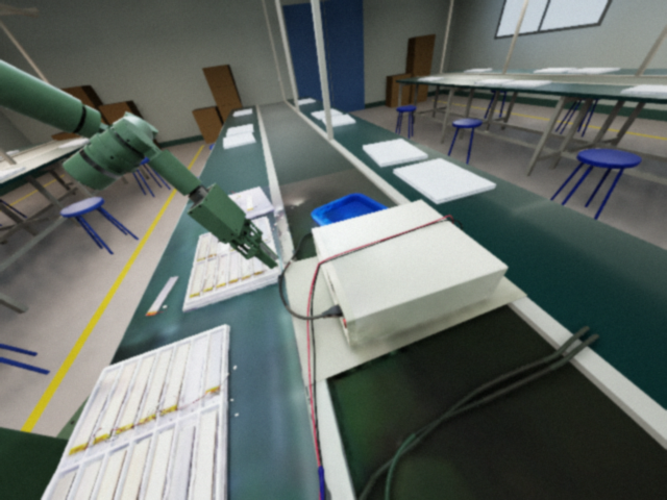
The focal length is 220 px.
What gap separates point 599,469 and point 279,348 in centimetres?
49.7

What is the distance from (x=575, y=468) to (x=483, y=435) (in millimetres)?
107

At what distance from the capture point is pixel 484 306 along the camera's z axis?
0.461 meters

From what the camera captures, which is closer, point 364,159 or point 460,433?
point 460,433

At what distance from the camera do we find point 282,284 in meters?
0.575

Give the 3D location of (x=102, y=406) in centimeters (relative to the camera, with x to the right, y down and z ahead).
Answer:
(-41.0, 27.8, 38.6)

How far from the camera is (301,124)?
210.2cm

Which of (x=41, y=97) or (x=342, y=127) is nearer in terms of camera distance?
(x=41, y=97)

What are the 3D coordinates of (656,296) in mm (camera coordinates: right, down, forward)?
(650, 93, 438)

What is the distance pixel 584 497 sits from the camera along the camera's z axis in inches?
10.73

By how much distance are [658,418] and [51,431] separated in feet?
6.740

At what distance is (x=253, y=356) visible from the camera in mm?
440

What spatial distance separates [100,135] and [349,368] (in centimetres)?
56.0

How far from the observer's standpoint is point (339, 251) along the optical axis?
0.486 m

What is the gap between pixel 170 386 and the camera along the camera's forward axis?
396mm

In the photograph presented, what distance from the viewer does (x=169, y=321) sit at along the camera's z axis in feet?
1.735

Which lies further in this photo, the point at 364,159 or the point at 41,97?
the point at 364,159
